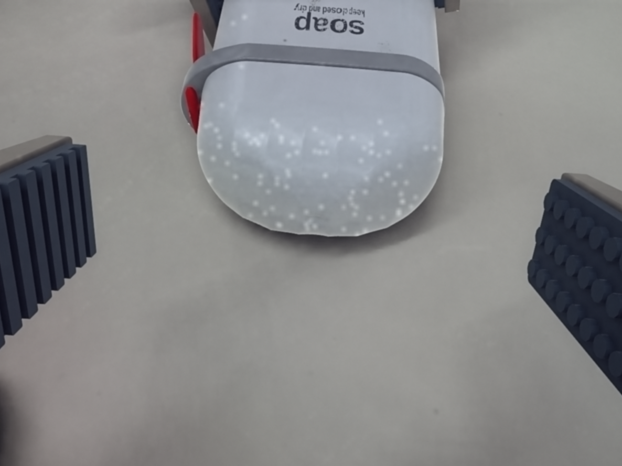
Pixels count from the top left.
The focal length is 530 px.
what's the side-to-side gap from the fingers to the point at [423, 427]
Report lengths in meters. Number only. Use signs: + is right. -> 0.028
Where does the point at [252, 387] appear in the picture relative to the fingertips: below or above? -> Below
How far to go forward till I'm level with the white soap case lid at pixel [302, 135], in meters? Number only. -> 0.027
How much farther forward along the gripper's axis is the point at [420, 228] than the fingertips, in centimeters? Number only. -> 5.5
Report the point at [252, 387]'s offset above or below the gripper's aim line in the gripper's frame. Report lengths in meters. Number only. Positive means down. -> 0.058
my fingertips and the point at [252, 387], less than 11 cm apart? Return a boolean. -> True
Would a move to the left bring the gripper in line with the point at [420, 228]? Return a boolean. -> False
